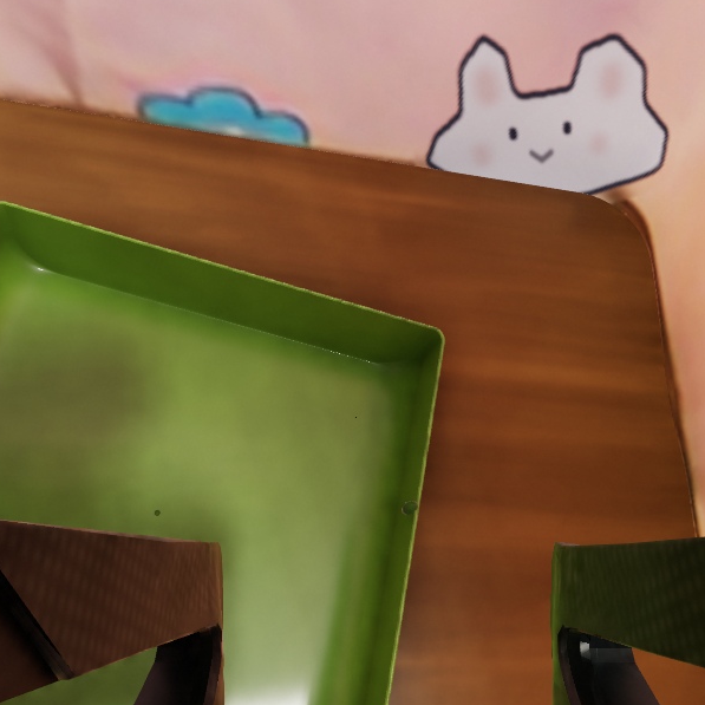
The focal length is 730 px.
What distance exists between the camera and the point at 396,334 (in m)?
0.324

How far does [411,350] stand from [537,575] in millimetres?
115

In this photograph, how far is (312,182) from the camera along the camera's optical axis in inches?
14.83

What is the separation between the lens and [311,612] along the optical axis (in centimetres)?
29.7

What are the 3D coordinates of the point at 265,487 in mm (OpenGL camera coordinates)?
(-37, -57, -312)

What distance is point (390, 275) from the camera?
14.44 inches

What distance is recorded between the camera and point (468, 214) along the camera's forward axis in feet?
1.287

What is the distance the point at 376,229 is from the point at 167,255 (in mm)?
117

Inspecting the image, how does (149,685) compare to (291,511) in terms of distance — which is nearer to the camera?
(149,685)

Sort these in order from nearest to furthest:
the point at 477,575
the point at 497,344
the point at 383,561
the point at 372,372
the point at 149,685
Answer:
the point at 149,685, the point at 383,561, the point at 477,575, the point at 372,372, the point at 497,344

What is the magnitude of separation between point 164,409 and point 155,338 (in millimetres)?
33

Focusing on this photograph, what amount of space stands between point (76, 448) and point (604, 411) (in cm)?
24.9

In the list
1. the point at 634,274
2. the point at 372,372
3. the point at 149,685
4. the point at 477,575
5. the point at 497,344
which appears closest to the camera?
the point at 149,685

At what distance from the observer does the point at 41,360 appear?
310 mm

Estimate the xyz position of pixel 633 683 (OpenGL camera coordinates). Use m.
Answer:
(0.030, -0.035, -0.078)

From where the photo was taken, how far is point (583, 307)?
1.270 ft

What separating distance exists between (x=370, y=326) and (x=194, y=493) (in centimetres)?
10.3

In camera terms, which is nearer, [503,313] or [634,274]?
[503,313]

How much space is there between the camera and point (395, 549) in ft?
0.962

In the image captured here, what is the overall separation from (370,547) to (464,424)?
7.6cm

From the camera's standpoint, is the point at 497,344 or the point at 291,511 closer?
the point at 291,511

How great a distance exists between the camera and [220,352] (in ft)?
1.080

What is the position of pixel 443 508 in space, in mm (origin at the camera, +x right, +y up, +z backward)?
(41, -70, -328)
